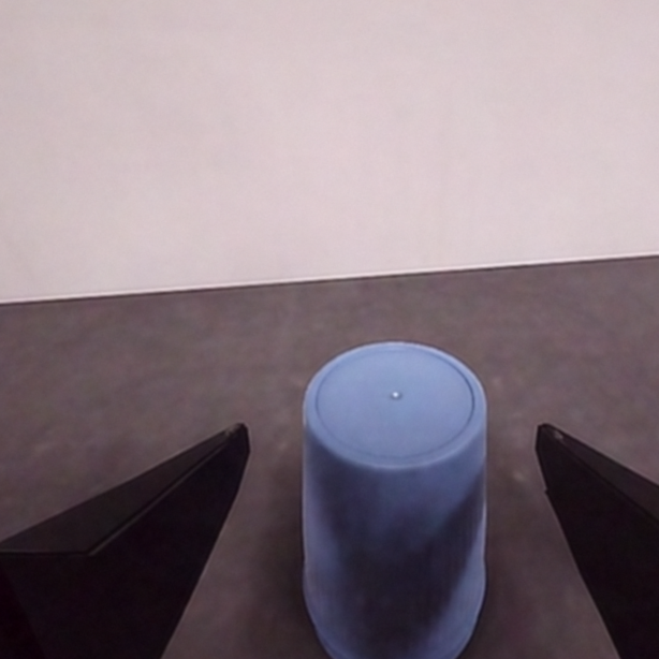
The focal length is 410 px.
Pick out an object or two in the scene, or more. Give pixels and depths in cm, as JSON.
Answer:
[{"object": "blue cup", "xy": [389, 611], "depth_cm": 13.2}]

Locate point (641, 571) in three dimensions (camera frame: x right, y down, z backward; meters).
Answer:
(0.062, 0.048, -0.068)

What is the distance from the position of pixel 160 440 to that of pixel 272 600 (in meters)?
0.14

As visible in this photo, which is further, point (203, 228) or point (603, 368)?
point (203, 228)

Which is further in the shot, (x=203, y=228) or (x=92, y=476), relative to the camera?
(x=203, y=228)

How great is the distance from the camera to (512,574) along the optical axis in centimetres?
18.8

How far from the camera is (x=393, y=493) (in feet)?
0.35

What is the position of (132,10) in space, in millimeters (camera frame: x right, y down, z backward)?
(-139, -240, -354)

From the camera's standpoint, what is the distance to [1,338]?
427 mm

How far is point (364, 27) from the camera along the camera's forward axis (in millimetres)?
352

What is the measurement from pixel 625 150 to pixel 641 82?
0.06 m

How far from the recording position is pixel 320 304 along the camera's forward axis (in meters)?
0.43

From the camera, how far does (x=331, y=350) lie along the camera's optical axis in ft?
1.18

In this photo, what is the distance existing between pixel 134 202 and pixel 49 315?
0.14 metres

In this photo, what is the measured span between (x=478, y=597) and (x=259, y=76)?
409 millimetres

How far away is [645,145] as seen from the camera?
0.40 m

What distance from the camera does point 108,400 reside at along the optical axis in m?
0.34

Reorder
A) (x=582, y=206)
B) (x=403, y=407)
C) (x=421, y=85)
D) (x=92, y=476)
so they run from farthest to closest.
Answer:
(x=582, y=206), (x=421, y=85), (x=92, y=476), (x=403, y=407)
